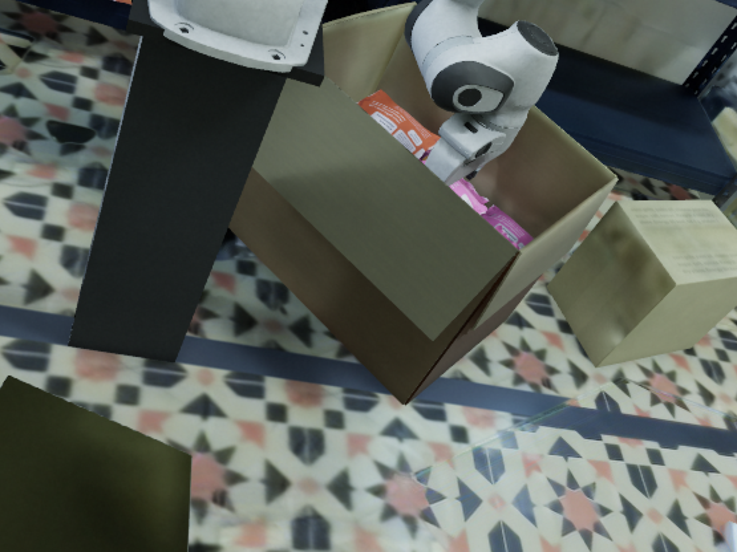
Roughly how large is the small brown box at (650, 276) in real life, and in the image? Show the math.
Actual size ~ 35.7 cm
Edge pixels: (580, 342), (720, 212)
Apparent size = sqrt((720 - 580)**2 + (342 - 212)**2) = 191 px
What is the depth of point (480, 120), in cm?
119.2
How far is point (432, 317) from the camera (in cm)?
105.3
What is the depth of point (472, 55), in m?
1.10
